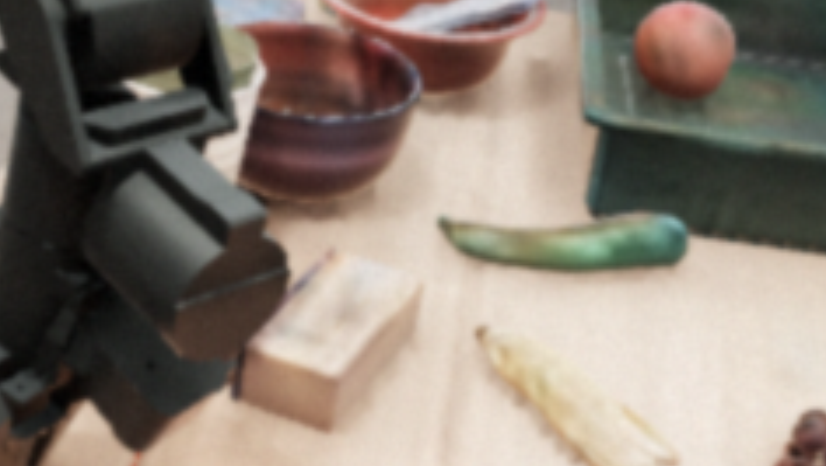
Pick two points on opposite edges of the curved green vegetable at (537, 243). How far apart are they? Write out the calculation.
Real span ≈ 14.4 cm
Endpoints: (452, 243), (689, 243)
Apparent span = 689 - 452 = 237 px
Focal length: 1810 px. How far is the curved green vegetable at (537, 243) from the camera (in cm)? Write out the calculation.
Depth = focal length · real span / apparent span = 1810 · 14.4 / 237 = 110.0 cm
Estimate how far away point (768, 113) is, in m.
1.298
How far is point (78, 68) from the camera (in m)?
0.671
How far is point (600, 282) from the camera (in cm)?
108.8
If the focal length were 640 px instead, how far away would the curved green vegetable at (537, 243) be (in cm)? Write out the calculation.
Depth = focal length · real span / apparent span = 640 · 14.4 / 237 = 38.9 cm
